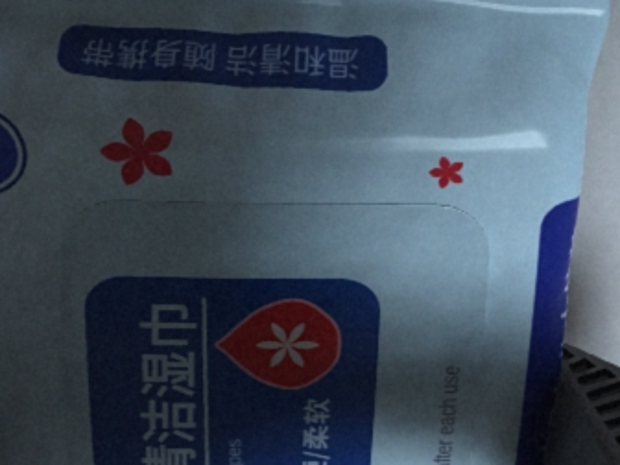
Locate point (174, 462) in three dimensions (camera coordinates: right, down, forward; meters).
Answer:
(-0.022, 0.037, 0.174)

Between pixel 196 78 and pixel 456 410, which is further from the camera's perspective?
pixel 456 410

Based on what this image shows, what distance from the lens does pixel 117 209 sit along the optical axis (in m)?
0.155

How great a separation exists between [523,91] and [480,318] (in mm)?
35

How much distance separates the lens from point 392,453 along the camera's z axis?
0.580 ft

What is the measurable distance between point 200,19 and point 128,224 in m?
0.031

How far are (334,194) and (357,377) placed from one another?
0.031 m

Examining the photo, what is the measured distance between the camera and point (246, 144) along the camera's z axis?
0.500 ft

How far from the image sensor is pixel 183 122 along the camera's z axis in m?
0.152

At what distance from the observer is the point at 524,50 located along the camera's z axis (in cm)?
15.5

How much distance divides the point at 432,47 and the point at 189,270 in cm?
4.7

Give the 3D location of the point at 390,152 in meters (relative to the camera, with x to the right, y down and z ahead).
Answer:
(0.011, -0.011, 0.154)

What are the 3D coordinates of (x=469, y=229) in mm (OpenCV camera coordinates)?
(23, 0, 159)

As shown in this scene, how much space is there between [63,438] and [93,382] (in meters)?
0.012

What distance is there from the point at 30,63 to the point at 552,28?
7.4 centimetres

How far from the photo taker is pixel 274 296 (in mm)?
162

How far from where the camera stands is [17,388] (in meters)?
0.168

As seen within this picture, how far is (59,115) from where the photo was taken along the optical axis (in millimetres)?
151

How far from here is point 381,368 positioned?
16.9 centimetres
